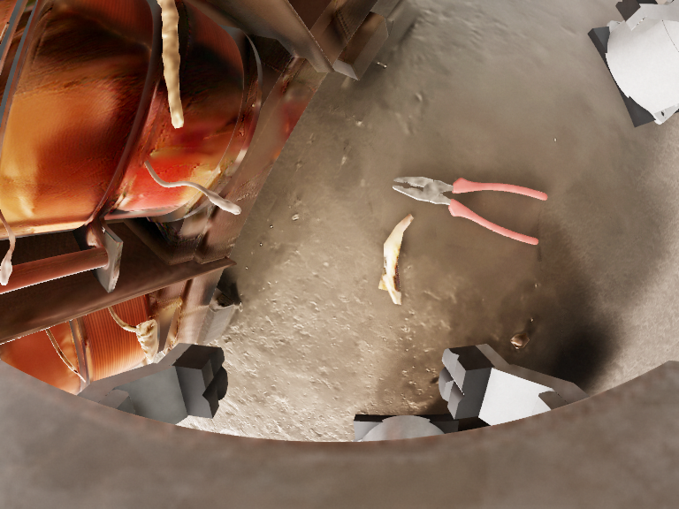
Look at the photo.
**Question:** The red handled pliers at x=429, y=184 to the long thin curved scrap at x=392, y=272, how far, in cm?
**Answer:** roughly 13 cm

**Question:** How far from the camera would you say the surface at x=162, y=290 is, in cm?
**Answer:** roughly 31 cm

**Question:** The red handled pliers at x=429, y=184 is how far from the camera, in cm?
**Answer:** roughly 36 cm

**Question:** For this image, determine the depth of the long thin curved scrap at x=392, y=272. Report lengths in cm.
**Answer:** roughly 40 cm

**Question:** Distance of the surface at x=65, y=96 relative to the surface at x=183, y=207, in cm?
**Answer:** roughly 18 cm

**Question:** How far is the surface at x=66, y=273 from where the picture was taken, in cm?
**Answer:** roughly 14 cm

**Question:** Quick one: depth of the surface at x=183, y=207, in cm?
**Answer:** roughly 27 cm

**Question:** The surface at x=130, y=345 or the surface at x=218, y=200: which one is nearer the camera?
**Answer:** the surface at x=218, y=200

